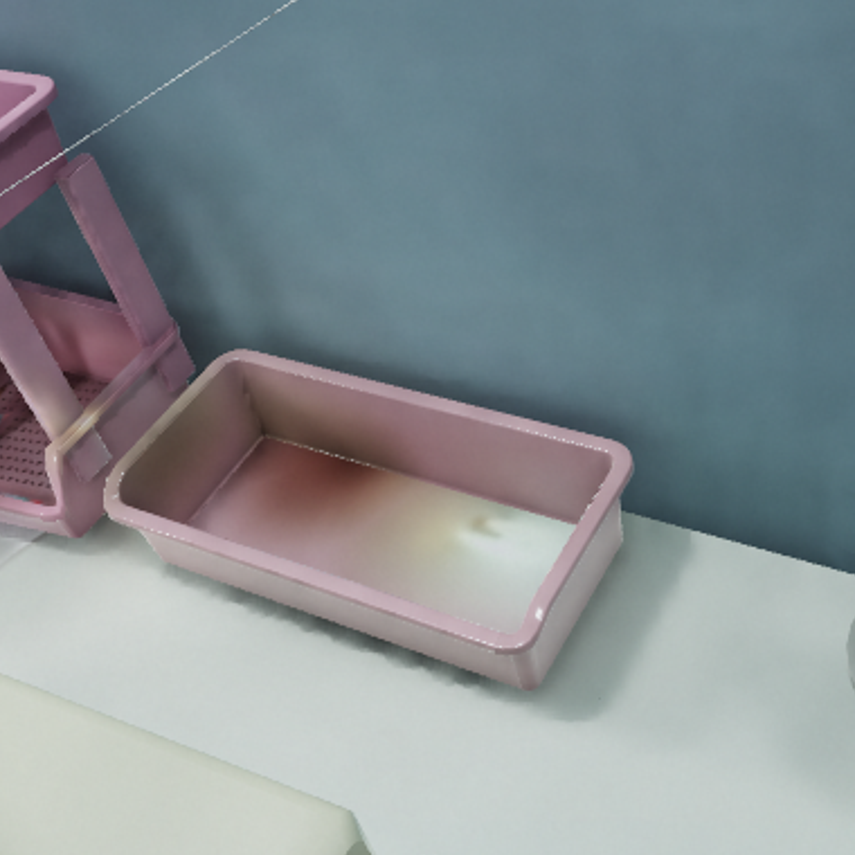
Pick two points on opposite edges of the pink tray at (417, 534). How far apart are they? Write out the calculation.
Physical size ~ 12.1 cm
Opposite edges: (325, 618), (407, 389)
Apparent size = sqrt((407 - 325)**2 + (618 - 389)**2) = 243 px
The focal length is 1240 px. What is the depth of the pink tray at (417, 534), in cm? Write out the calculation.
Distance from the camera = focal length * physical size / apparent size = 1240 * 12.1 / 243 = 61.7 cm
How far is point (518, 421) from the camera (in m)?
0.595
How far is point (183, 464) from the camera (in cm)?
65.3
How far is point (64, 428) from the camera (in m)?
0.636
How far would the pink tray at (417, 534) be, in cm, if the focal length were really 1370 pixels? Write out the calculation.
Distance from the camera = focal length * physical size / apparent size = 1370 * 12.1 / 243 = 68.2 cm
